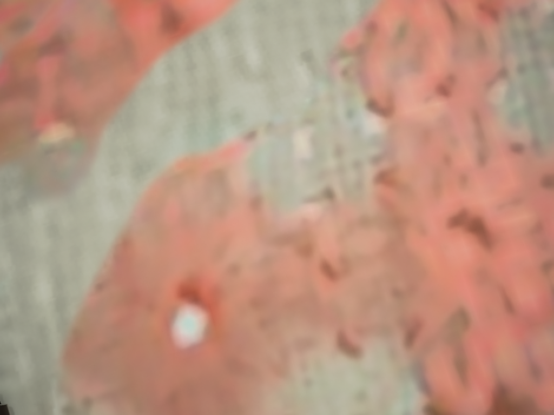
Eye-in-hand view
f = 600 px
- How far from the camera would you say the point at column 6, row 408 is?
A: 14.4 cm
B: 23.3 cm
C: 8.9 cm
- C
- How far does the camera sit from the point at column 1, row 407?
A: 8.8 cm
B: 3.1 cm
C: 5.2 cm
- A
- What is the distance between the point at column 6, row 408 and the point at column 1, row 407, measured point to point?
- 0.1 cm.
